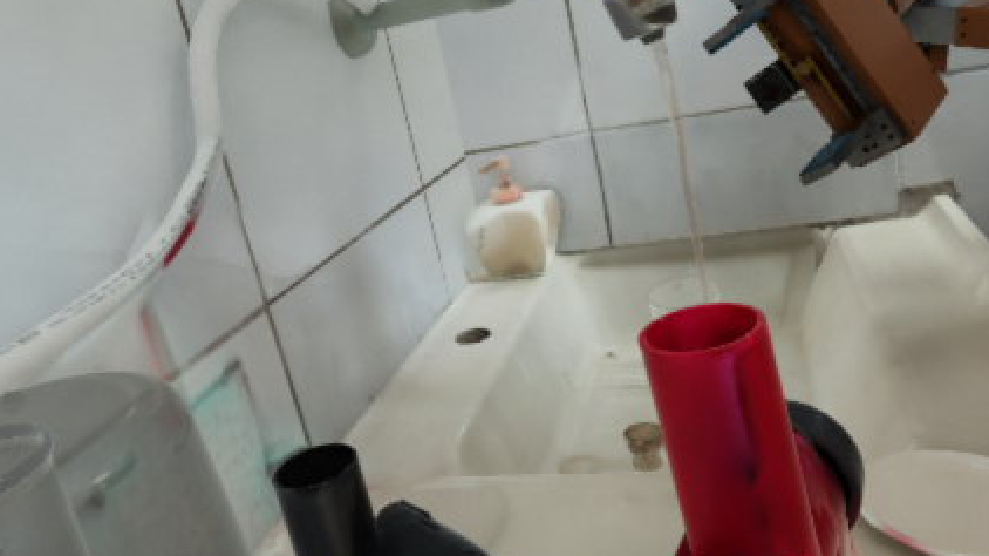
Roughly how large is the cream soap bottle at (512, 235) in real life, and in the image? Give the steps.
Real size: about 9.6 cm
Edge pixels: (471, 242), (557, 229)
Size in the image = sqrt((557 - 471)^2 + (242 - 229)^2) = 87 px
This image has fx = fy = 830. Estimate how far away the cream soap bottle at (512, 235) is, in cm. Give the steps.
Depth = focal length * real size / size in the image = 830 * 9.6 / 87 = 91.6 cm
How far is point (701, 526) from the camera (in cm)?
23.0
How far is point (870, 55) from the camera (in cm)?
54.1
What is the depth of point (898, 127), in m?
0.531
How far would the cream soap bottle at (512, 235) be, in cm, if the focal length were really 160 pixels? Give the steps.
Depth = focal length * real size / size in the image = 160 * 9.6 / 87 = 17.7 cm
